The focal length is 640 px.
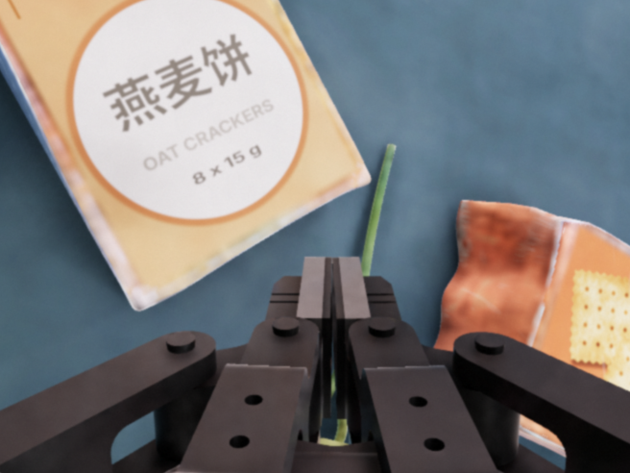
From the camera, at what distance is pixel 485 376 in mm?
106

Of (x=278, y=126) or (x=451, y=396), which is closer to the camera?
(x=451, y=396)

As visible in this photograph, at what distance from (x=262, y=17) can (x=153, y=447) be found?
156mm

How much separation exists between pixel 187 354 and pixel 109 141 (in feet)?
0.37

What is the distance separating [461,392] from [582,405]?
2.0 cm

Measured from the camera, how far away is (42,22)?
0.20 metres

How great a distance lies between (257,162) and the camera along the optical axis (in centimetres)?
21.9

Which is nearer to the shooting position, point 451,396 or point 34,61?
point 451,396

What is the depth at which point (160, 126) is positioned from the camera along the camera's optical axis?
208mm

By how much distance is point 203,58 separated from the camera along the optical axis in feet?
0.70

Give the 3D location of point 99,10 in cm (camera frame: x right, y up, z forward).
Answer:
(-7.0, 7.4, 20.2)

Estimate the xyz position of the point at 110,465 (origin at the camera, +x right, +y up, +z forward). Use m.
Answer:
(-0.031, -0.034, 0.099)

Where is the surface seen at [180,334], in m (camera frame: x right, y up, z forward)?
(-0.024, -0.017, 0.114)

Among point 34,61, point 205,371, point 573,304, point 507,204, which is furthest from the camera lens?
point 507,204

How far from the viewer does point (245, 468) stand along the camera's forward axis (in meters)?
0.08

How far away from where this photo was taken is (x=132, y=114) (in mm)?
204

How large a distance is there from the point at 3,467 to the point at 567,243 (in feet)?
0.71

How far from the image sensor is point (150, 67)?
0.21m

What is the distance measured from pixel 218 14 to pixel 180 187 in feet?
0.20

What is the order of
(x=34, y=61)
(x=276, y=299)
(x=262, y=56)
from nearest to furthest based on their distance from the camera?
1. (x=276, y=299)
2. (x=34, y=61)
3. (x=262, y=56)

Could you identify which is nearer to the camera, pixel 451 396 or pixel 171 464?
pixel 451 396

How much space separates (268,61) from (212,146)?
1.48 inches

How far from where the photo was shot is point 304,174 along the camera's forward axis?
0.23 metres
